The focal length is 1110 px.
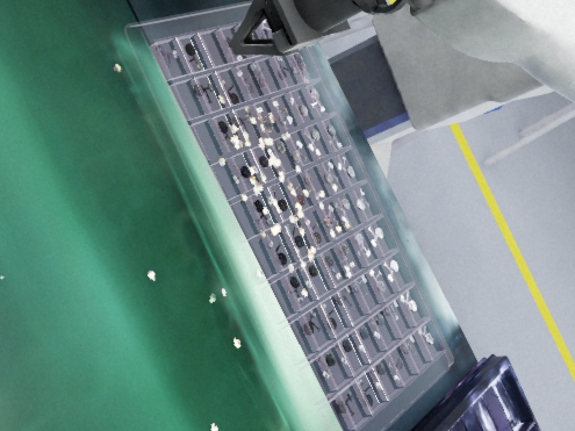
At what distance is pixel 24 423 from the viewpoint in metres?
0.812

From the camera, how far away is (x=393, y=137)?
5.997ft

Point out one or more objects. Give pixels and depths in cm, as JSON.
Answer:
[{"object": "gridded tray", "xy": [180, 84], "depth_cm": 105.1}]

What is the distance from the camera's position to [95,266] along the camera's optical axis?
90.8cm

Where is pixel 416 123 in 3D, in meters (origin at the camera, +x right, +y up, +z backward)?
(0.167, 0.118, -1.423)

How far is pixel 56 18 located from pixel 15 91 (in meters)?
0.095

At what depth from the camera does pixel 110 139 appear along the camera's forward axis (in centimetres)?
96.6

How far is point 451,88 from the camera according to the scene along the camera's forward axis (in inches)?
54.54

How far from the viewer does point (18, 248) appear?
855 millimetres

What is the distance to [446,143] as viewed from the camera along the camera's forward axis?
9.947 feet

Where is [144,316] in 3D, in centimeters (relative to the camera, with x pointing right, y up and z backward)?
(-11.8, -8.3, -93.1)

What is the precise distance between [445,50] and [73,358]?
70.6 centimetres

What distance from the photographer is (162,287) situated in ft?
3.139

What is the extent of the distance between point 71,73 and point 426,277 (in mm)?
512
